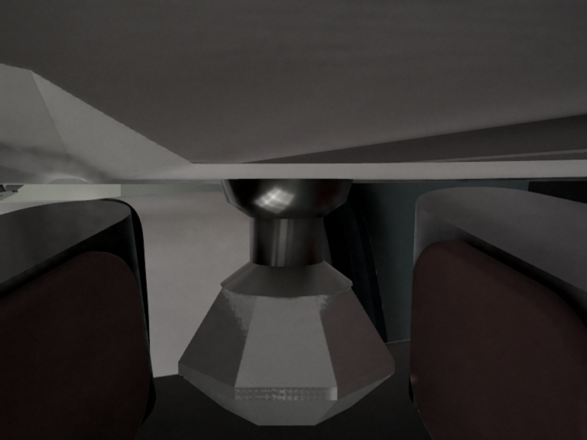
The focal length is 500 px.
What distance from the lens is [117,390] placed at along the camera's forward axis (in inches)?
2.65

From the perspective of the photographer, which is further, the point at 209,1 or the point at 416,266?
the point at 416,266

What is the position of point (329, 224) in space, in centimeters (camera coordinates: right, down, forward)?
(8.5, 1.0, 120.2)

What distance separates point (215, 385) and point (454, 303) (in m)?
0.03

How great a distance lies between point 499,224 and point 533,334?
19mm

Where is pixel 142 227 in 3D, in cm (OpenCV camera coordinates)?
(-31.4, 1.5, 103.9)

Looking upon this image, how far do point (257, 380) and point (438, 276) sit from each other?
26mm

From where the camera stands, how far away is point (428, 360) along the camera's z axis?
0.226 feet

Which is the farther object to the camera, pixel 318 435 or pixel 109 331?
pixel 318 435

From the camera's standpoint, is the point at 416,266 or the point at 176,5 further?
the point at 416,266

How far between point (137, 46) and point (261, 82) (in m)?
0.02

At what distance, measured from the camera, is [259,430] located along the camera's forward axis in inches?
5.18

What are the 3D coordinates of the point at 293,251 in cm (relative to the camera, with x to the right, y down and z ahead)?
(0.0, 0.4, 6.3)

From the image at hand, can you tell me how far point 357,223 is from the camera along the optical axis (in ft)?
3.86

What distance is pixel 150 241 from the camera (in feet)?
3.38

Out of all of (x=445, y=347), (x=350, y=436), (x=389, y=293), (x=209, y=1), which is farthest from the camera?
(x=389, y=293)

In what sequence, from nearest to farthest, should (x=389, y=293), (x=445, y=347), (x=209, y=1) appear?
(x=209, y=1), (x=445, y=347), (x=389, y=293)

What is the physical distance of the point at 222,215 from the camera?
110.7 centimetres

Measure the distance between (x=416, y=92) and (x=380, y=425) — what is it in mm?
91

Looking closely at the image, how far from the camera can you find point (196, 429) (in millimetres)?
132

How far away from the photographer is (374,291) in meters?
1.13

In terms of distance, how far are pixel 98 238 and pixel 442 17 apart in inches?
1.93

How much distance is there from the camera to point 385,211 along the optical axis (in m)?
1.21
